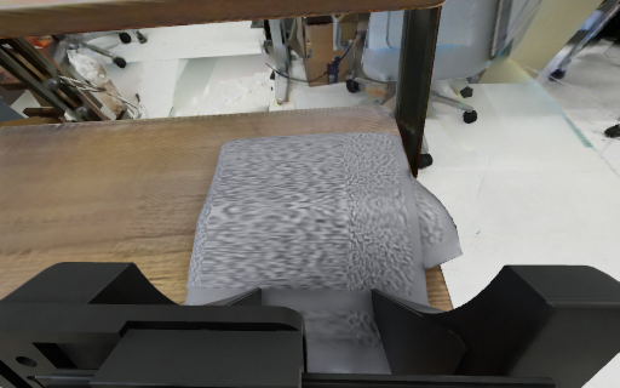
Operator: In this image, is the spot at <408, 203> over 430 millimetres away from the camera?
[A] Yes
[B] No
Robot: [B] No
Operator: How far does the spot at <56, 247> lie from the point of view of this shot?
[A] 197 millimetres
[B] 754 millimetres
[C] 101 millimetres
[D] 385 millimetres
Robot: [A] 197 millimetres
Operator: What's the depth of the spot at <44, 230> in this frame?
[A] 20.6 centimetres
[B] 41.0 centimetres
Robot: [A] 20.6 centimetres
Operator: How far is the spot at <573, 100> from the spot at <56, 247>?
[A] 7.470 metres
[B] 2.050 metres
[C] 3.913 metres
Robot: [B] 2.050 metres
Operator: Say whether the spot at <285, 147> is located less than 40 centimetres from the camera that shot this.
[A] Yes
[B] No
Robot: [A] Yes
